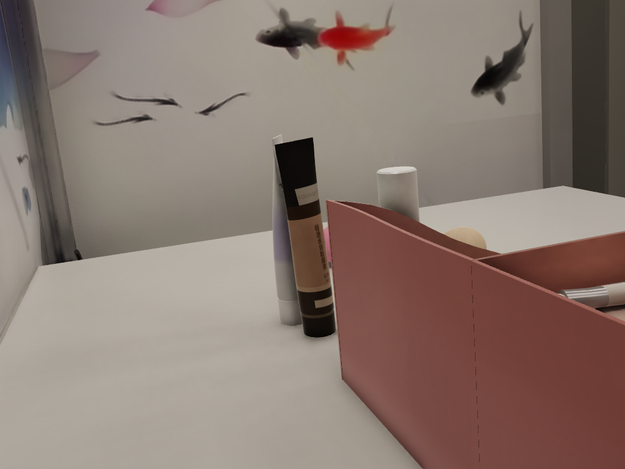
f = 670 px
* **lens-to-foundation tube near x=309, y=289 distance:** 46.9 cm
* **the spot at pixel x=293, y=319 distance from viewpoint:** 50.5 cm
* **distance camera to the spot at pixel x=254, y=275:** 65.3 cm
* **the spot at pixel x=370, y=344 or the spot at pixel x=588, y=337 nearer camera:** the spot at pixel x=588, y=337
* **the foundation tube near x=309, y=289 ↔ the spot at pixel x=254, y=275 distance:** 19.1 cm
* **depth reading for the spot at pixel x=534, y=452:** 21.7 cm
